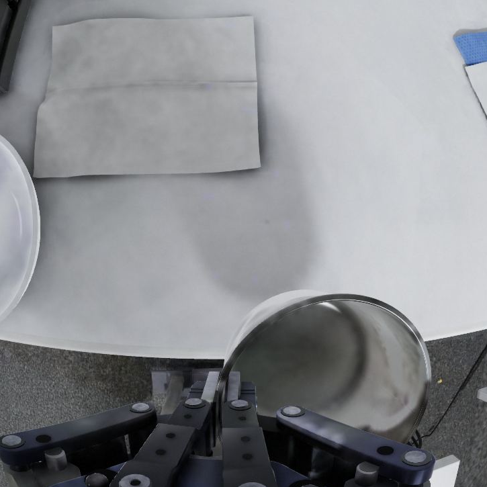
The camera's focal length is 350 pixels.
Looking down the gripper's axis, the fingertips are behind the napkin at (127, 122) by 3.7 inches.
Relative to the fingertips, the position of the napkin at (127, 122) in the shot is higher.
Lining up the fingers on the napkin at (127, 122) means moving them 3.3 inches left and 6.6 inches up.
